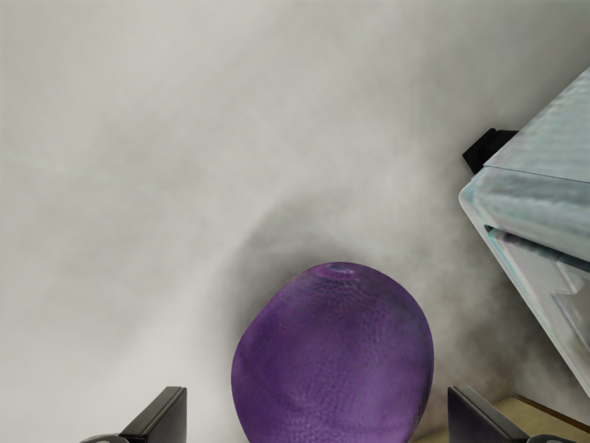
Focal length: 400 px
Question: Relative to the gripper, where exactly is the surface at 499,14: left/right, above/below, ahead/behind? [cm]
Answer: To land the fingertips on the surface at 499,14, translate the gripper 8.0cm right, 15.4cm up and 2.0cm forward.

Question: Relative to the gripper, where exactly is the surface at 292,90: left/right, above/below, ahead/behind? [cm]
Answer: To land the fingertips on the surface at 292,90, translate the gripper 0.8cm left, 11.6cm up and 0.7cm forward.

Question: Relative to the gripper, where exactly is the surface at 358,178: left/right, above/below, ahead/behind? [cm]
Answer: To land the fingertips on the surface at 358,178, translate the gripper 2.0cm right, 8.5cm up and 2.5cm forward.

